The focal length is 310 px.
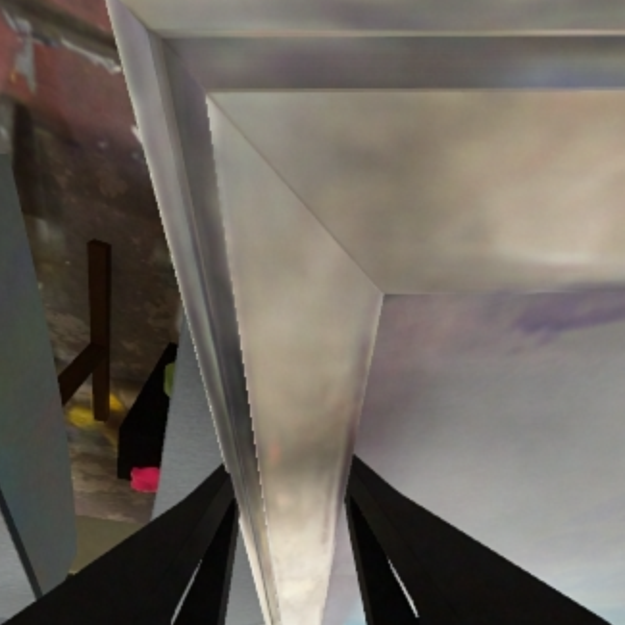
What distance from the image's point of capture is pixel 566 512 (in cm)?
15.0

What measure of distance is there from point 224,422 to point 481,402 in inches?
3.50

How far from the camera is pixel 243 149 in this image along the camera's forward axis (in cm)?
4.7

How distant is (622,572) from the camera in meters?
0.20

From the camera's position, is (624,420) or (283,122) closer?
(283,122)

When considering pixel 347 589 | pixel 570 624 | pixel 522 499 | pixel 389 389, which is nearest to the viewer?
pixel 570 624

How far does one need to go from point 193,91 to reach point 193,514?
0.247ft

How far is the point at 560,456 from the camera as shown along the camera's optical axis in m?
0.13

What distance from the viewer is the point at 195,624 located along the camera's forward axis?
0.06m

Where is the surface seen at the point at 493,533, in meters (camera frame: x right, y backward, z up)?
(0.102, -0.158, -0.129)

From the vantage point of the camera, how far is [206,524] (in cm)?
5.9

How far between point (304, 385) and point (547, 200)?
2.05 inches

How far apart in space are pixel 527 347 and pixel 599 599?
12.70 inches

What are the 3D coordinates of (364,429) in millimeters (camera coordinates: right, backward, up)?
(19, -109, -46)

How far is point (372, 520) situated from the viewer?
67mm

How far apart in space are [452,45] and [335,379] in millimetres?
55

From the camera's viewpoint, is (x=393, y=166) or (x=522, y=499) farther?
(x=522, y=499)

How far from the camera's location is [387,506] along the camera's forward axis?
0.06 m

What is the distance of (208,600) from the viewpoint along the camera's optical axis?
65mm

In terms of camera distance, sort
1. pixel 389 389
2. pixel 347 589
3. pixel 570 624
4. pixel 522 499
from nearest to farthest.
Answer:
1. pixel 570 624
2. pixel 389 389
3. pixel 522 499
4. pixel 347 589

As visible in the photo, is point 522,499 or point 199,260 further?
point 522,499

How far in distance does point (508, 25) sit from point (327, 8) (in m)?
0.02

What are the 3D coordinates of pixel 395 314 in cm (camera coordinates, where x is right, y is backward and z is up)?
(2.2, -8.8, -0.3)
